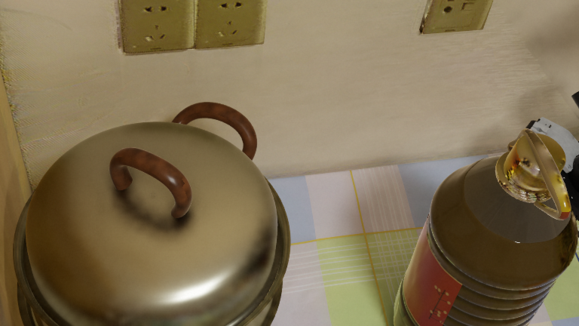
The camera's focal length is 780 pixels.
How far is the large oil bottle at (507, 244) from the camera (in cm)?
78.5
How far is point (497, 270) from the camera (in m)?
0.787
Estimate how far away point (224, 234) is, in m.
0.743
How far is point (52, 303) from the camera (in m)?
0.738
